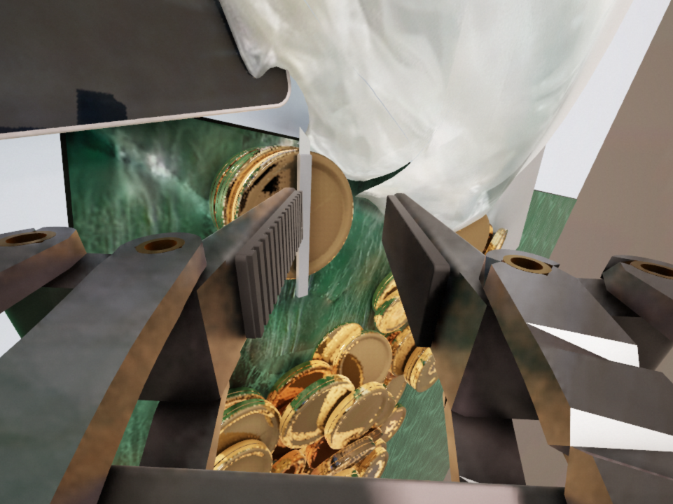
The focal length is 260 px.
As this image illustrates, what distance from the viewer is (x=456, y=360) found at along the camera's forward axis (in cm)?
4.3

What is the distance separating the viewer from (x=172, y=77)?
0.12 meters

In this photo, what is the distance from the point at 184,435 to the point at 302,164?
4.55 inches

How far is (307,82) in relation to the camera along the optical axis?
5.86 inches

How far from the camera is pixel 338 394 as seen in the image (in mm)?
232

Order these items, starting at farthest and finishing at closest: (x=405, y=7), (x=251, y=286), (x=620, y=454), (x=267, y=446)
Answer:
(x=267, y=446) → (x=405, y=7) → (x=251, y=286) → (x=620, y=454)

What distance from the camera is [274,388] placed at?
0.24m

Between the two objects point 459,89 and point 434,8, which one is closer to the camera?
point 434,8

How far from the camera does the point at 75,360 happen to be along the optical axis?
1.9 cm

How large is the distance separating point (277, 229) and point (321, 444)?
0.27 meters

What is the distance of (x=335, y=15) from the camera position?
0.12 m

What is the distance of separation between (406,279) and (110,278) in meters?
0.06

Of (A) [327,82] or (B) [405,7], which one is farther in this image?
(A) [327,82]

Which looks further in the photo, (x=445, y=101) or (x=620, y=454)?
(x=445, y=101)

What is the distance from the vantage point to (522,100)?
0.18 m

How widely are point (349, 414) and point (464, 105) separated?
0.26m

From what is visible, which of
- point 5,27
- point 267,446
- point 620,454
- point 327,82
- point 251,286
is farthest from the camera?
point 267,446

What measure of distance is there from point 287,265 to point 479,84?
0.16 metres

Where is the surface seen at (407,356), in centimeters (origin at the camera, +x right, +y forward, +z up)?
(9.1, 32.9, -13.4)

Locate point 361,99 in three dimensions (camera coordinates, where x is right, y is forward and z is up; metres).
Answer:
(0.014, 0.144, 0.083)

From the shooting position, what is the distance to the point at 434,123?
0.16 metres

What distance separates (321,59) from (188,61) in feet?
0.20

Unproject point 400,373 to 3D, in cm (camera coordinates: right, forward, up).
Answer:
(8.2, 33.1, -15.6)
